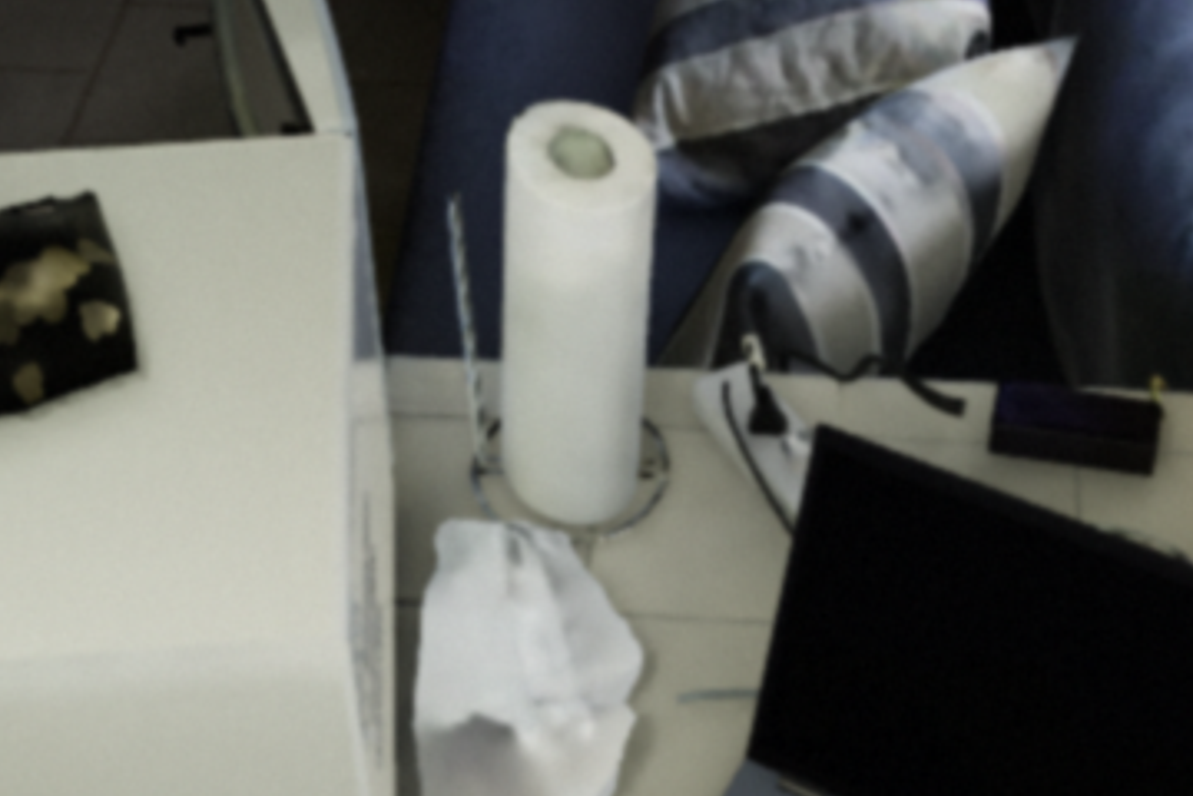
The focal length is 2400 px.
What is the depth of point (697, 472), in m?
1.545
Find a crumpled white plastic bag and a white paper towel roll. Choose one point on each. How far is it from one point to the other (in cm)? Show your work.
Crumpled white plastic bag: at (518, 731), depth ≈ 133.5 cm
White paper towel roll: at (598, 180), depth ≈ 134.3 cm
Difference across the image ≈ 30.9 cm
Depth difference = 134.3 - 133.5 = 0.8 cm
Straight-line distance = √(difference across the image² + depth difference²) = √(30.9² + 0.8²) = 30.9 cm
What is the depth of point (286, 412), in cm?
117.4
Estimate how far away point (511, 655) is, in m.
1.384
